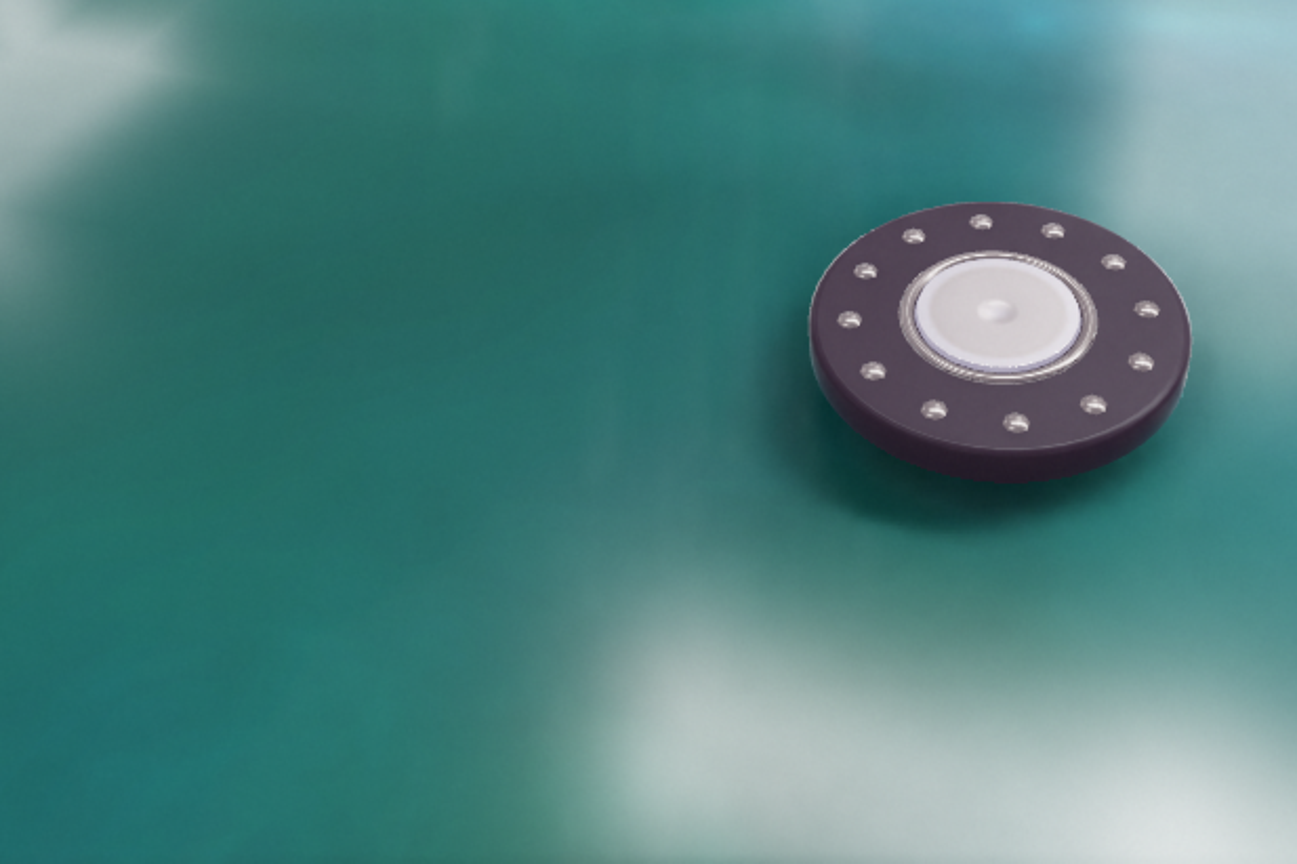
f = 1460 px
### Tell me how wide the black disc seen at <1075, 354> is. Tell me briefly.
0.041 m

